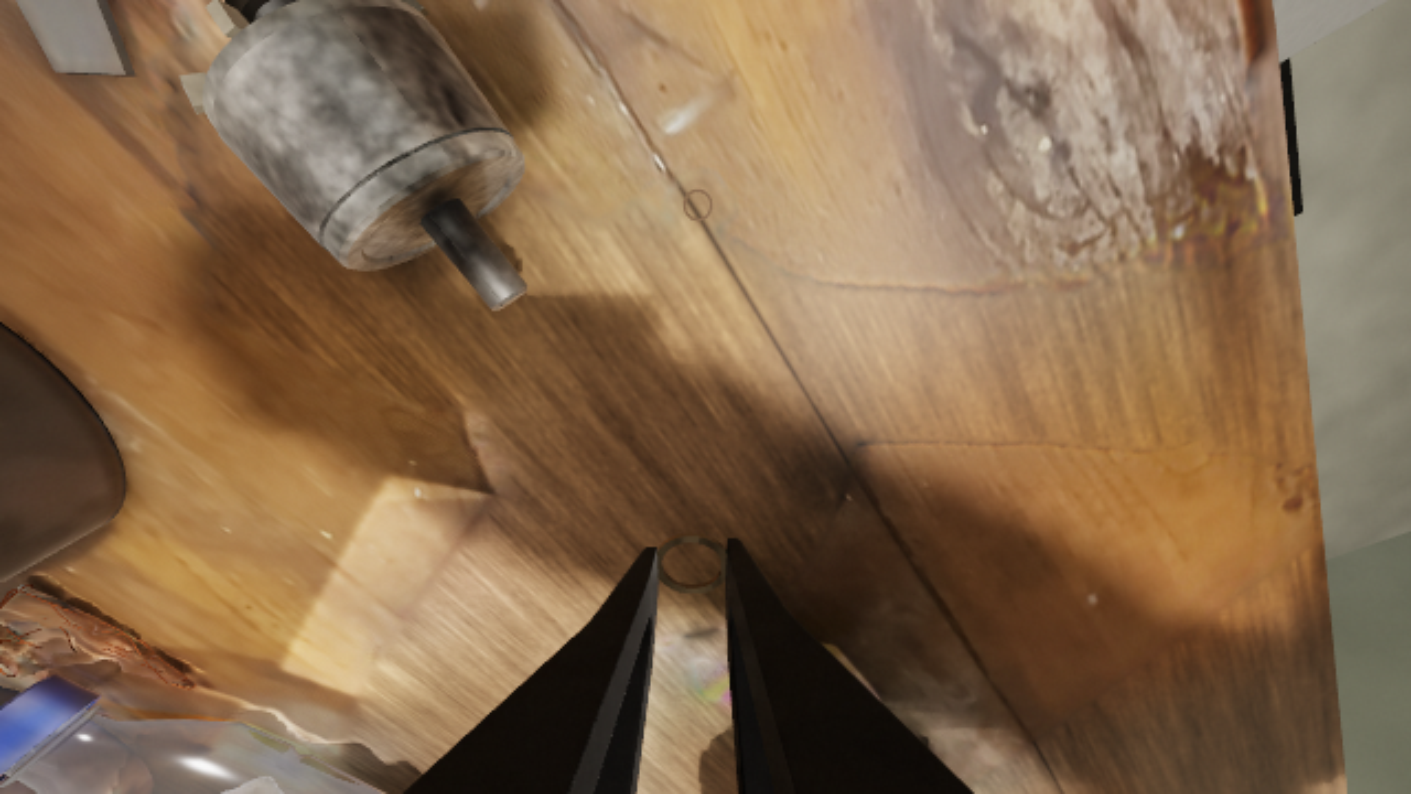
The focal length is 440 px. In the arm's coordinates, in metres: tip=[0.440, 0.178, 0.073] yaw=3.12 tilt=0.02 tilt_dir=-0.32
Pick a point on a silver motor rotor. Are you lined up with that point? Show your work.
Silver motor rotor: at (351, 164)
Where the gripper would land: (699, 438)
Error right in the image ≈ -0.068 m
Error up in the image ≈ 0.089 m
Image right, in the arm's axes = (cos(yaw), sin(yaw)) = (cos(3.12), sin(3.12)) = (-1.000, 0.022)
Image up, in the arm's axes = (-sin(yaw), cos(yaw)) = (-0.022, -1.000)
Move = error right × image right + error up × image up = -0.068 × (-1.000, 0.022) + 0.089 × (-0.022, -1.000) = (0.066, -0.090) m
Target = tip + move = (0.440, 0.178) + (0.066, -0.090) = (0.506, 0.088) m
Distance to move = √(0.066² + (-0.090)²) = 0.112 m
Lined up (within 0.02 m)? 0.112 ≥ 0.02, so no
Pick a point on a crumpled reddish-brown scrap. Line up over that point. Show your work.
Crumpled reddish-brown scrap: at (34, 638)
Where the gripper would land: (699, 438)
Error right in the image ≈ -0.334 m
Error up in the image ≈ -0.123 m
Image right, in the arm's axes = (cos(yaw), sin(yaw)) = (cos(3.12), sin(3.12)) = (-1.000, 0.022)
Image up, in the arm's axes = (-sin(yaw), cos(yaw)) = (-0.022, -1.000)
Move = error right × image right + error up × image up = -0.334 × (-1.000, 0.022) + (-0.123) × (-0.022, -1.000) = (0.337, 0.116) m
Target = tip + move = (0.440, 0.178) + (0.337, 0.116) = (0.777, 0.294) m
Distance to move = √(0.337² + 0.116²) = 0.356 m
Lined up before moving (within 0.02 m)? 0.356 ≥ 0.02, so no
